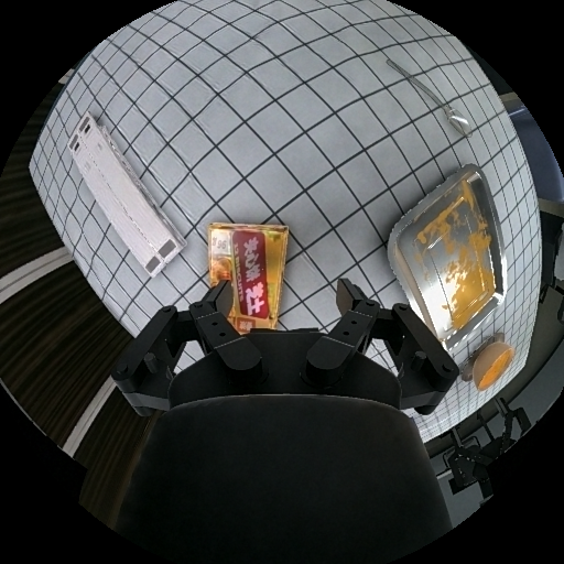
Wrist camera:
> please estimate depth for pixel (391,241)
0.184 m or so.
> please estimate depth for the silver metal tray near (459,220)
0.182 m or so.
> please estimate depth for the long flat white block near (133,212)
0.183 m or so.
